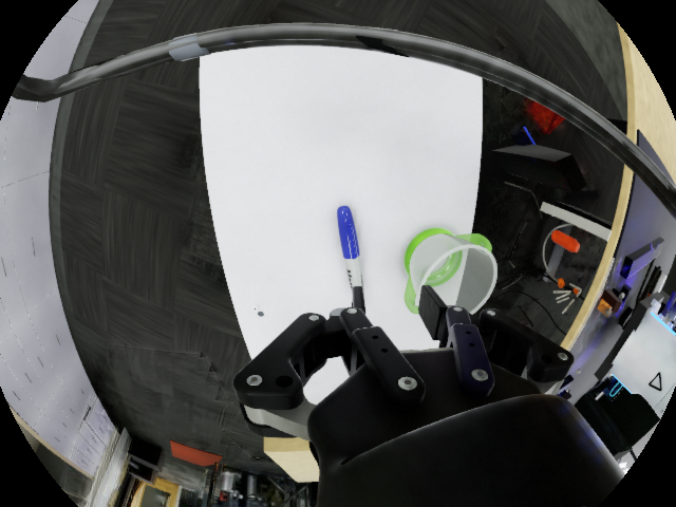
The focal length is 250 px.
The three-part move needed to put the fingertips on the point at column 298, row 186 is 7.8cm left, 7.5cm up and 8.9cm forward.
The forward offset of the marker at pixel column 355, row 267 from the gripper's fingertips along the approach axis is 9.4cm.
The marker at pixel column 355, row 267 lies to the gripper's left.
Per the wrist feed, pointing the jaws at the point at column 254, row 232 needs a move up.
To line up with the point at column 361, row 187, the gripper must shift left.
